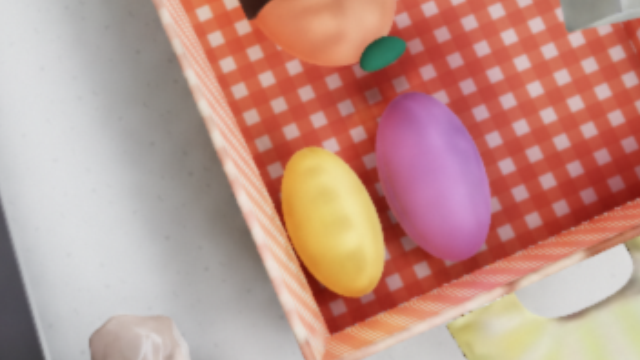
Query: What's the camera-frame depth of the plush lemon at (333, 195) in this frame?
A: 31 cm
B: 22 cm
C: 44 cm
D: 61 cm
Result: D
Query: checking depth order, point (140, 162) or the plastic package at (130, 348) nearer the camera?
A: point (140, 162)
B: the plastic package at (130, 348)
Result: B
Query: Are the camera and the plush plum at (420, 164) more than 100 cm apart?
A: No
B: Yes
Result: A
